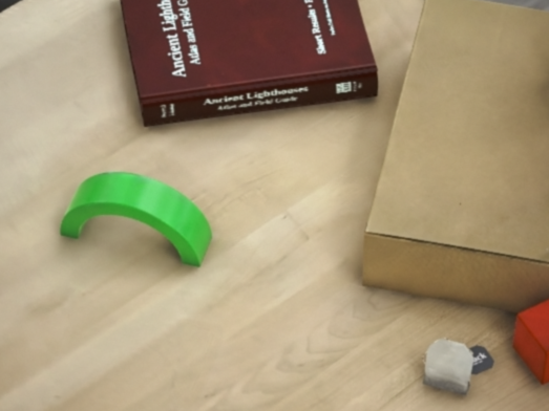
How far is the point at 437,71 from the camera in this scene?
6.953 ft

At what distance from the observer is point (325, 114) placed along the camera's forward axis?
2.201 metres

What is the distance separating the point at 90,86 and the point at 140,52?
66 mm

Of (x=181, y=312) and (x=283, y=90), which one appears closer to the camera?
(x=181, y=312)

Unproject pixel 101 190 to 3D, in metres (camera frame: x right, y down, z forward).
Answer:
(-0.165, -0.015, 2.055)

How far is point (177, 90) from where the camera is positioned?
85.56 inches

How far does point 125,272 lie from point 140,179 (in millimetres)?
92

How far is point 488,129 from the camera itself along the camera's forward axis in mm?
2069

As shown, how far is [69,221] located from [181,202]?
11.3 centimetres

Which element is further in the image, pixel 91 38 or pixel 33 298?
pixel 91 38

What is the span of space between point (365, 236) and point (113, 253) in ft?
0.845

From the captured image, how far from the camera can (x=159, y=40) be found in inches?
87.34

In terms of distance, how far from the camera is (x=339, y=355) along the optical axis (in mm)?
2007

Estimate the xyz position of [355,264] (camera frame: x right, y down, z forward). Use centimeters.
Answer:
(7.8, 5.7, 207.6)

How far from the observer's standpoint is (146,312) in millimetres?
2042

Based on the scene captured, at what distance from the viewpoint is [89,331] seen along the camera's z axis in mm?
2029

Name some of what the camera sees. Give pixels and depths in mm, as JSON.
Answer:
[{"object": "dark red book", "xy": [233, 36], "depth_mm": 2220}, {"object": "white tea bag", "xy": [440, 359], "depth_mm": 1957}, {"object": "green arch block", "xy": [112, 198], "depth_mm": 2041}]
